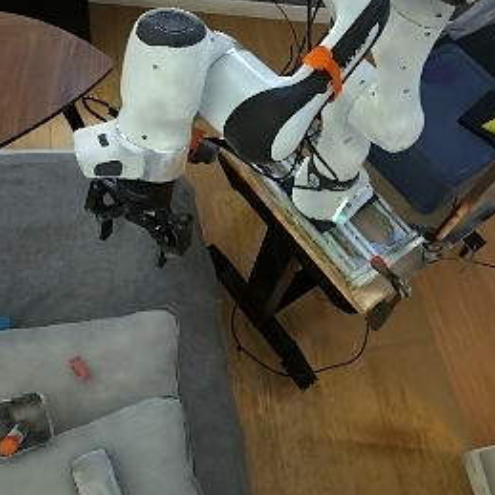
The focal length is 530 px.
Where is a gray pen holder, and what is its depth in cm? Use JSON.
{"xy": [23, 404], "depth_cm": 103.2}
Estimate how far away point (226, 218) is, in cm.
220.6
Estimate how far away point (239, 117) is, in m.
0.583
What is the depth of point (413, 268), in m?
1.353
